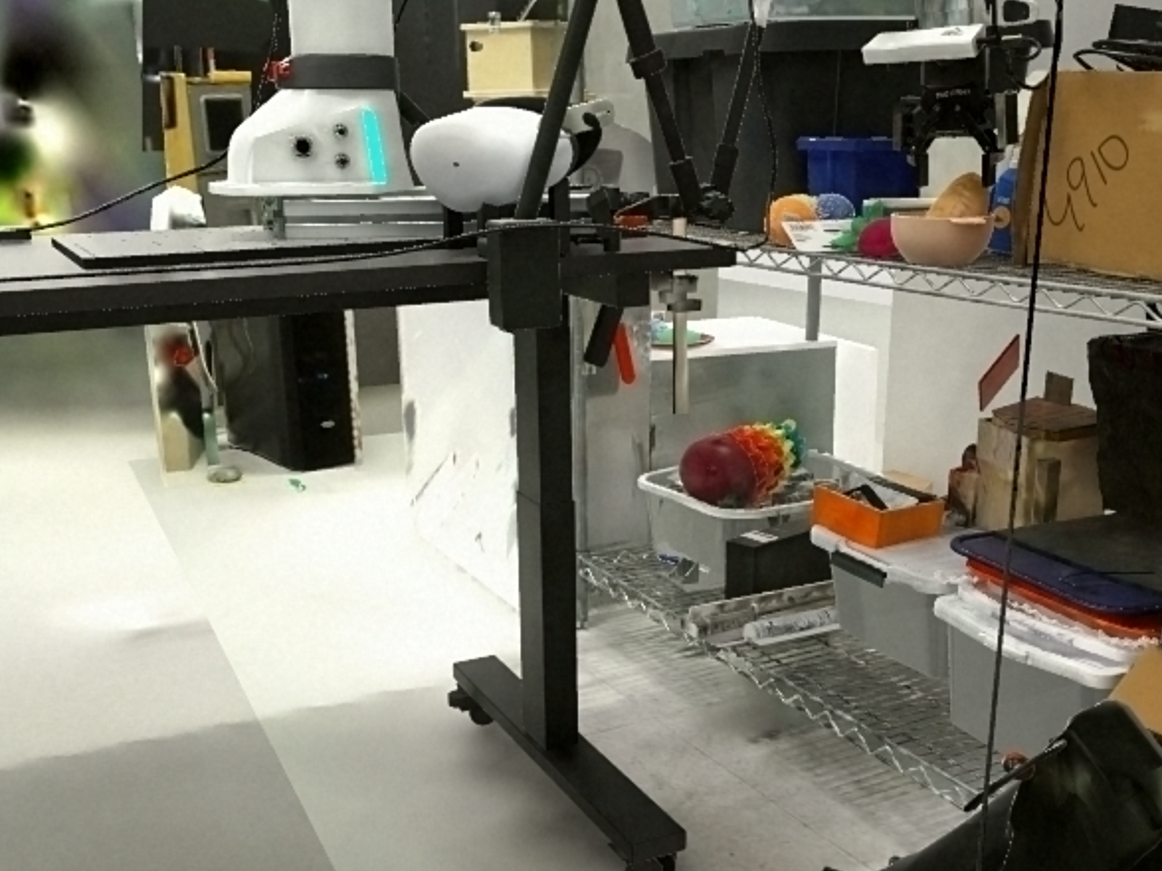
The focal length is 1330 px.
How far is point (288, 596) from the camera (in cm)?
264.1
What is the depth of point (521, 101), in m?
1.31
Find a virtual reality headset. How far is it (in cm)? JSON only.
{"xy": [487, 143], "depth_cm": 126.6}
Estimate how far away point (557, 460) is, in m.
1.67
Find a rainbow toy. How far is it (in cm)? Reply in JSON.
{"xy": [739, 478], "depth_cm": 217.8}
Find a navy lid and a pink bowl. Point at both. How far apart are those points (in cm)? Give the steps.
Navy lid: at (1089, 594), depth ≈ 155.7 cm
Pink bowl: at (968, 234), depth ≈ 152.5 cm
Offset in the image plane ≈ 44.2 cm
Depth offset = 155.7 - 152.5 = 3.2 cm
Total distance = √(offset in the image plane² + depth offset²) = √(44.2² + 3.2²) = 44.3 cm
